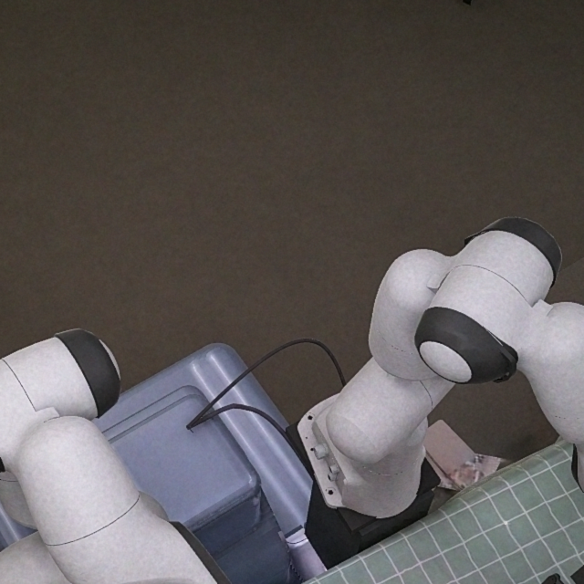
The z-distance from the camera to the point at x=67, y=459 is 1.31 m.
The distance from the point at x=336, y=490 to the point at x=573, y=399 is 0.67 m.
Taking the point at x=573, y=399 as the reference, the point at x=216, y=346 is farther away by 1.13 m.
